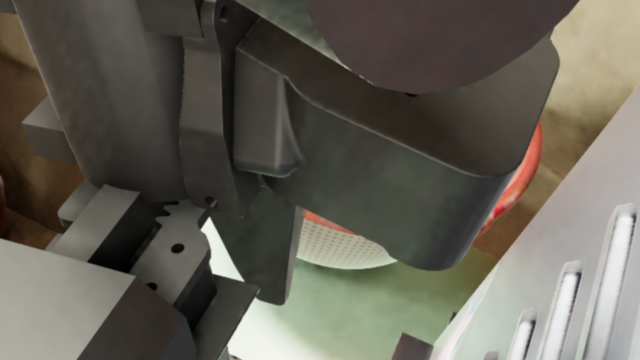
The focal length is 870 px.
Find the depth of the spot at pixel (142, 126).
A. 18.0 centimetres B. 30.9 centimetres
A. 18.0 centimetres
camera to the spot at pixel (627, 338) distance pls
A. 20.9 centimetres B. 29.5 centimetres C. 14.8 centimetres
A. 20.9 centimetres
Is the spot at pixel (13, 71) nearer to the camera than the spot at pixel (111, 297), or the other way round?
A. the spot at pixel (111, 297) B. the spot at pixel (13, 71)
A. the spot at pixel (111, 297)
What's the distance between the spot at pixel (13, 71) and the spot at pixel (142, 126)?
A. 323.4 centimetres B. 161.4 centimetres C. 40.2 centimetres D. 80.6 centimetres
D. 80.6 centimetres
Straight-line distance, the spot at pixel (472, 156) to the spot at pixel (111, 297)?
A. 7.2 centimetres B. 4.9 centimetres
A. 7.2 centimetres
